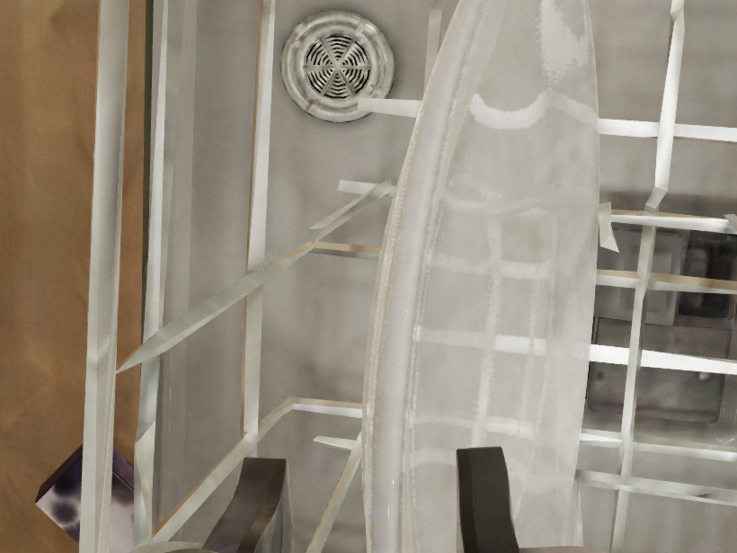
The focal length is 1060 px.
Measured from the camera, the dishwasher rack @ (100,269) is 214 mm away.
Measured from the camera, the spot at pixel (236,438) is 808 mm away.
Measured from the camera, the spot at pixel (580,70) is 300 mm away.
